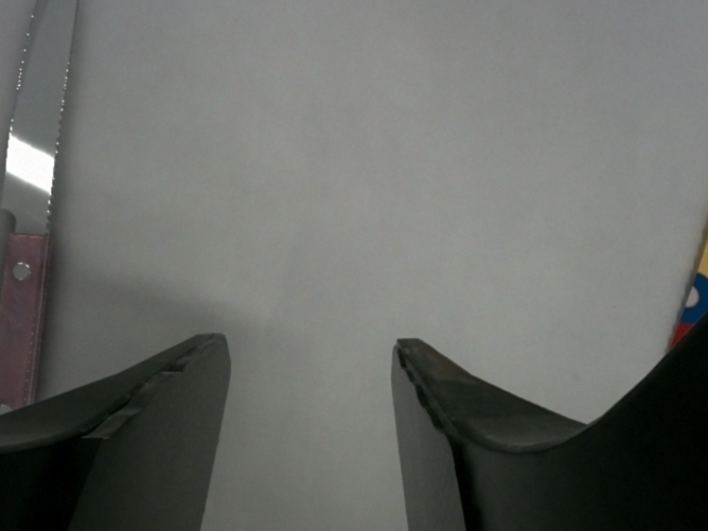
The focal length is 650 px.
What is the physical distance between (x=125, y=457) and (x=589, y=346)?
0.18 metres

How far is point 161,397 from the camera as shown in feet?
0.29

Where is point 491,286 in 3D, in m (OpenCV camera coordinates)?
(0.047, 0.007, 0.222)

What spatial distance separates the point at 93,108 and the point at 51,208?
0.04 m

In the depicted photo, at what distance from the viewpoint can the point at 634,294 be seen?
223mm

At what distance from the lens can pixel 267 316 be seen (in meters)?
0.22

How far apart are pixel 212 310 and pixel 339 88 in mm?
88

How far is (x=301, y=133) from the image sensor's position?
0.743 ft

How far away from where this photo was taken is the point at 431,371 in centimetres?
10.2

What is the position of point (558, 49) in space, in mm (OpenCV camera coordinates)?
(72, -76, 232)

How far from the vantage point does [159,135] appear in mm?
225

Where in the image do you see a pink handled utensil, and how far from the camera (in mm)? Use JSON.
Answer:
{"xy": [36, 91], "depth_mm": 222}

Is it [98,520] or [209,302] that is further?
[209,302]

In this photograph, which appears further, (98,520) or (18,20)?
(18,20)

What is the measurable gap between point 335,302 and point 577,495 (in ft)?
0.60

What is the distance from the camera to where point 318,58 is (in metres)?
0.23

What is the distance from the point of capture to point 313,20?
0.23 meters
